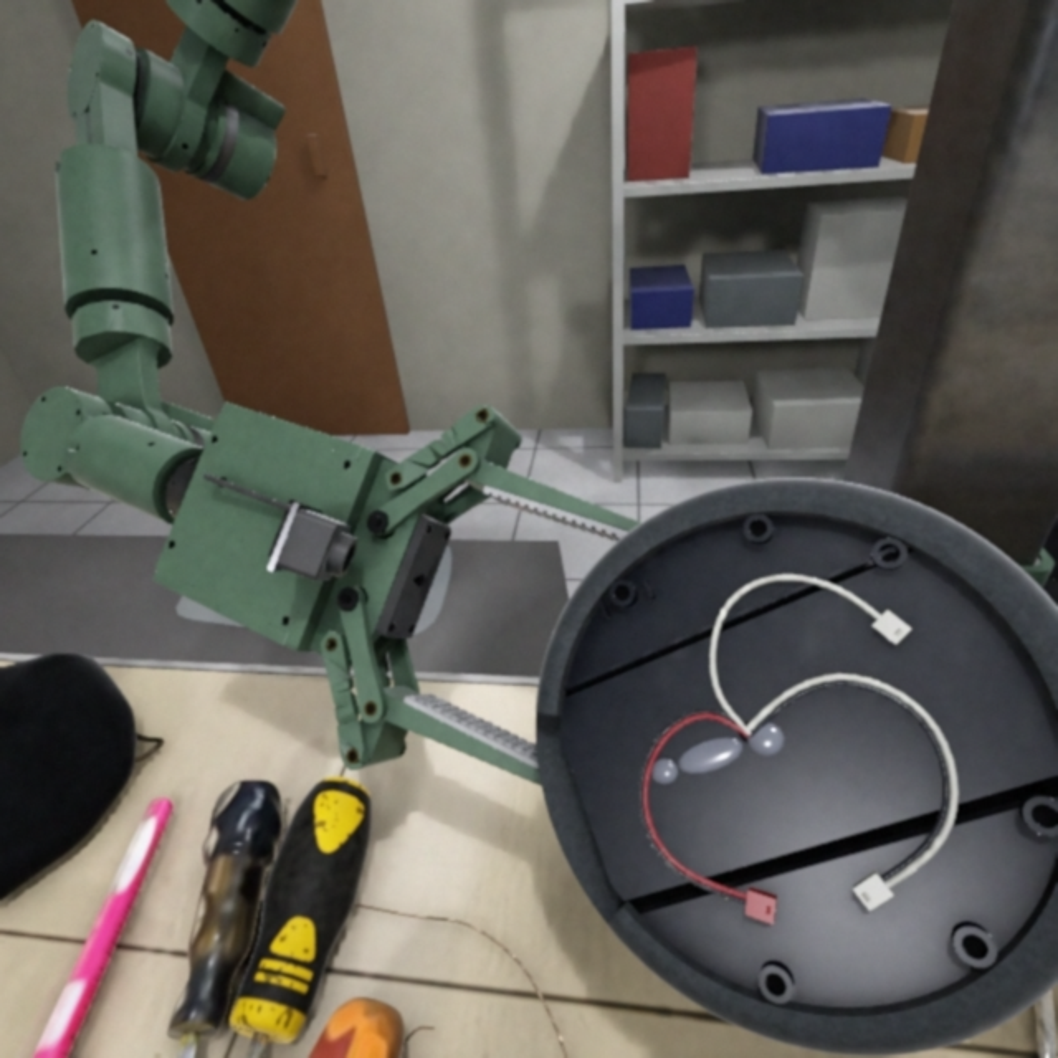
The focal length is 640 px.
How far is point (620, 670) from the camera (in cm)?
20.8
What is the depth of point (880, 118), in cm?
163.2
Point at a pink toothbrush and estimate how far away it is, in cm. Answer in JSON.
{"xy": [65, 1022], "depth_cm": 26.2}
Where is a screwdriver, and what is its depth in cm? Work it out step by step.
Pixel: (228, 842)
Edges: (195, 911), (254, 927)
Span in pixels = √((254 − 195)² + (927 − 911)²) = 61 px
Real span ≈ 2.6 cm
Depth = focal length × real span / span in pixels = 640 × 2.6 / 61 = 27.3 cm
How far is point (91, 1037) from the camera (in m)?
0.266
